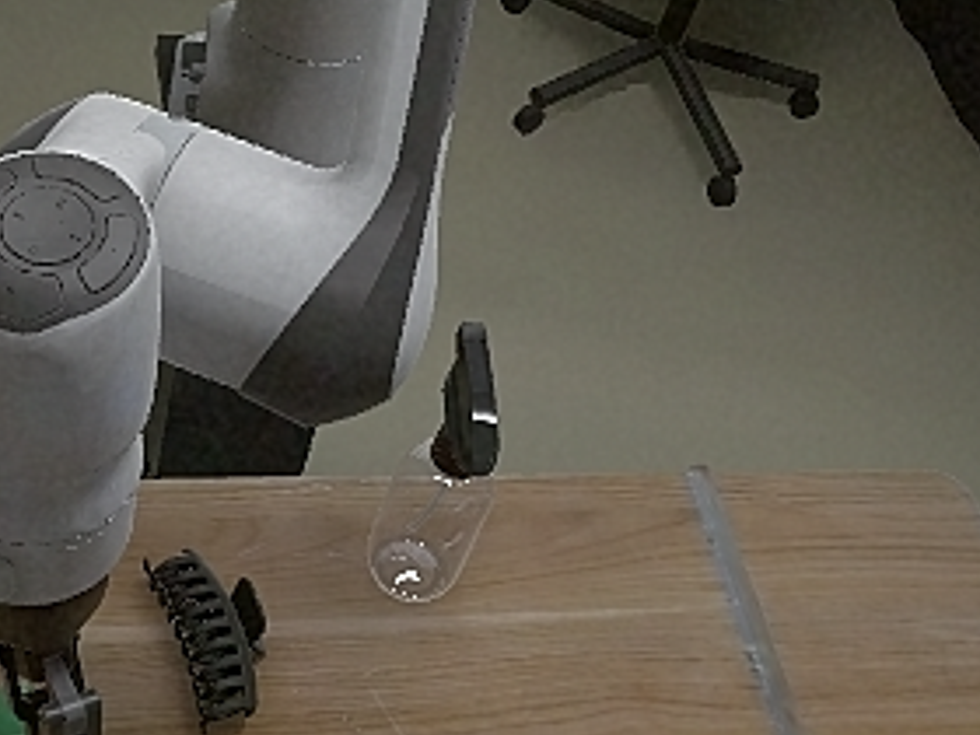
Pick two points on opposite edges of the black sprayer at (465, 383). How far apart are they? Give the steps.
Real span ≈ 9.3 cm
Endpoints: (465, 322), (465, 478)
Apparent span = 478 - 322 = 156 px
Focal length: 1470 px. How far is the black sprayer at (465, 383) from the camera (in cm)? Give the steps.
Depth = focal length · real span / apparent span = 1470 · 9.3 / 156 = 87.6 cm
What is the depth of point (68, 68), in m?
2.563
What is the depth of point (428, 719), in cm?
88.2
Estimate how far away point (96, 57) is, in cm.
259.5
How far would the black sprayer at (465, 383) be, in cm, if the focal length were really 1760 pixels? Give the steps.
Depth = focal length · real span / apparent span = 1760 · 9.3 / 156 = 104.9 cm
